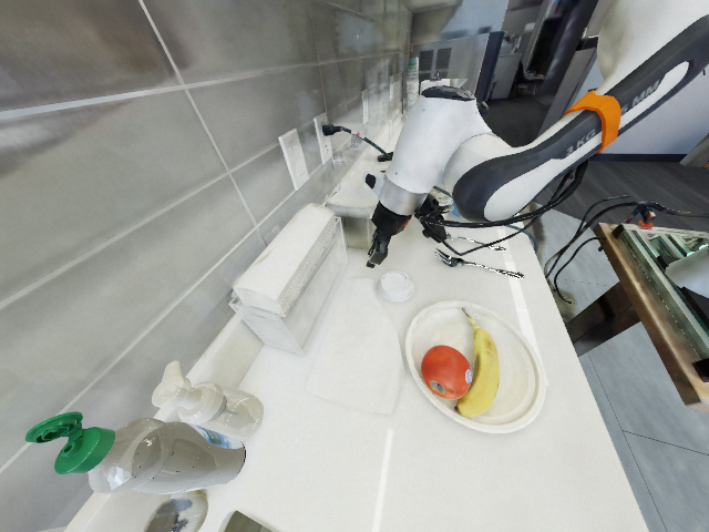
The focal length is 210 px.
How far is the white paper towel at (356, 330) from where the picture was taken in centimetres?
Answer:
Approximately 44 centimetres.
how far behind the yellow banana at (486, 367), depth-wise, is the clear paper towel holder at (334, 252) in centimetres?
Answer:
I'd say 14 centimetres.
Can you tell me whether the red fruit at (443, 378) or the dish soap bottle at (152, 456) is closer to the camera?
Answer:
The dish soap bottle is the nearer one.
How long would a straight line from pixel (281, 111) to the white paper towel at (356, 330) be in centimetres?
Answer:
Around 48 centimetres.
